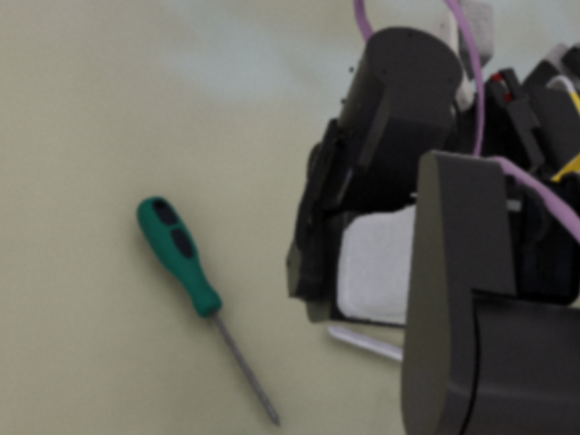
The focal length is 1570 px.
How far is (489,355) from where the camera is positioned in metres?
0.598

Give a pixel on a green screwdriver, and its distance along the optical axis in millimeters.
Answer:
(179, 247), 1116 millimeters

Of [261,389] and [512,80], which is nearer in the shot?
[512,80]

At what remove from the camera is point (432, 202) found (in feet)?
2.103

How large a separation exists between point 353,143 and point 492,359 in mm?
297

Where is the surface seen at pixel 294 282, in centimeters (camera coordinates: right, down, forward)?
(0.3, 3.5, 86.2)

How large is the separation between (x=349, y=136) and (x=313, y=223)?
0.052 metres

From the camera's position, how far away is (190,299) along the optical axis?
1.107m

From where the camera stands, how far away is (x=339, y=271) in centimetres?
83.4

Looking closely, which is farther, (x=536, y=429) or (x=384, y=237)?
(x=384, y=237)

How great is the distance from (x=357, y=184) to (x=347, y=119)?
0.039 metres

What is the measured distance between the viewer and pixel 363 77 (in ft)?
2.793

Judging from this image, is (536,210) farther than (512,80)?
No

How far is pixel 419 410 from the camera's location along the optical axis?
62.3cm

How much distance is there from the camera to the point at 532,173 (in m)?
0.944

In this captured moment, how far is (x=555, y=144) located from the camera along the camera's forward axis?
95.4 centimetres

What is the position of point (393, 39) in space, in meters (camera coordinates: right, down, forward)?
(0.057, -0.098, 0.864)

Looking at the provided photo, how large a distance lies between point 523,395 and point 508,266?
0.053m
